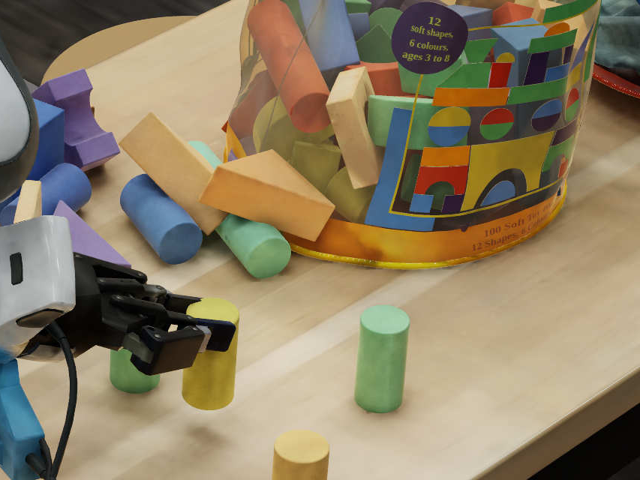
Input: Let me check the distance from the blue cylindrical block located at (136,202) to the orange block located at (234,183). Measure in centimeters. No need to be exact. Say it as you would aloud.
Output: ten centimetres
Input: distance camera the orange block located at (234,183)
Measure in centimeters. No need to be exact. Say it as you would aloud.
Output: two hundred twenty-eight centimetres
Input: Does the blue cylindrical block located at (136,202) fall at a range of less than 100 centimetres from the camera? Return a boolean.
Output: false
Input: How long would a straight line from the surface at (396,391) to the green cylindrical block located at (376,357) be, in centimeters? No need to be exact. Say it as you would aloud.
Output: four centimetres
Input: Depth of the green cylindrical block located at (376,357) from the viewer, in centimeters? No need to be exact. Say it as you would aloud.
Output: two hundred fourteen centimetres
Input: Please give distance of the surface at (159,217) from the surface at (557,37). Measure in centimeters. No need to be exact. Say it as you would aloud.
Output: thirty-four centimetres
